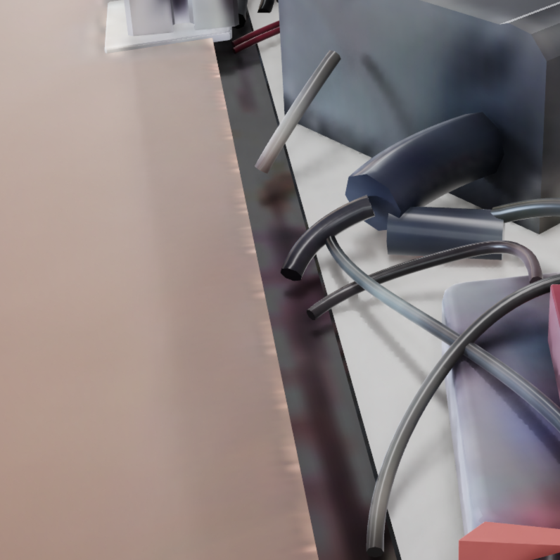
In the real scene, pixel <72, 438> and pixel <281, 24> are separated by 0.217 meters, point to point.
The camera is separated from pixel <21, 430> by 0.283 meters.
For pixel <431, 377> versus pixel <198, 311>, the deeper object is pixel <198, 311>.
Pixel <21, 430> lies at a distance from pixel <431, 377> of about 0.088 meters.
Of pixel <201, 499> and pixel <195, 146>, the more distant from the viewpoint is pixel <195, 146>.
Pixel <198, 311> and pixel <195, 146> are 0.107 meters apart.
Between pixel <281, 24> and pixel <72, 438>, the one more in the foreground is pixel <72, 438>.
